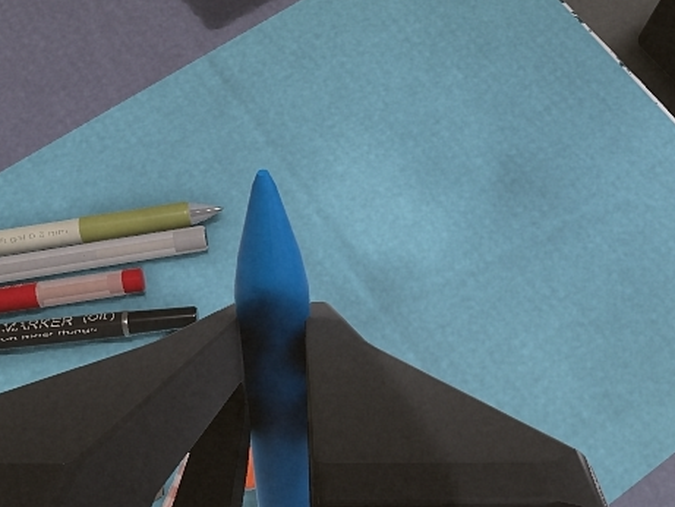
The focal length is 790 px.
From where the picture was taken, the black marker at pixel 78,333 is about 313 millimetres away.
The distance from the camera to the spot at 472,148 is 351 millimetres.
The distance between the lens and the spot at 40,422 is 61 millimetres.
From where the picture was taken, the spot at 160,271 is about 332 millimetres away.
Seen from the camera, the red gel pen at pixel 40,298 lies at a depth of 318 millimetres.
Between the spot at 158,46 and the spot at 666,491, the one that lies farther from the camera is the spot at 158,46.
From the viewpoint of this photo, the white green pen at pixel 106,223 is 326 millimetres away.
The spot at 438,166 is at a depth of 348 millimetres.
